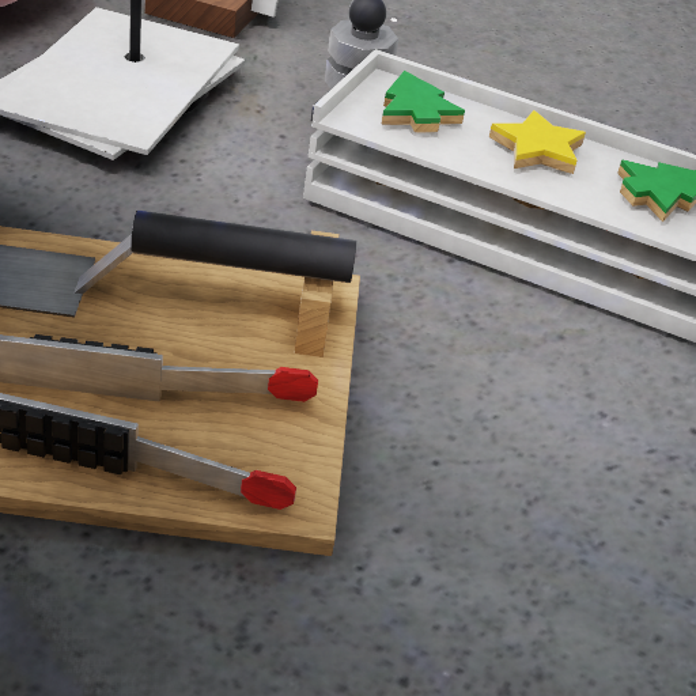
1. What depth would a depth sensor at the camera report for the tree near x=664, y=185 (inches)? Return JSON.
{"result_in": 19.0}
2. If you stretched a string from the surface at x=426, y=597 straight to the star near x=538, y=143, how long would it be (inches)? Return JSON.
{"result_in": 7.8}
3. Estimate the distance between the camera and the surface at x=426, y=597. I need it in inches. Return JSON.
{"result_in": 14.9}
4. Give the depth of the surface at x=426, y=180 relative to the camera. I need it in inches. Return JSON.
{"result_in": 20.0}
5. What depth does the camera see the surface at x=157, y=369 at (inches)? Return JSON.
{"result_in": 16.0}
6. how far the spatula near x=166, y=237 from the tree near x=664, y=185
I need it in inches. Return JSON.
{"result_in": 7.4}
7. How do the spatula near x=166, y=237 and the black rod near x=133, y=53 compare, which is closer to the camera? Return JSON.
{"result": "spatula"}
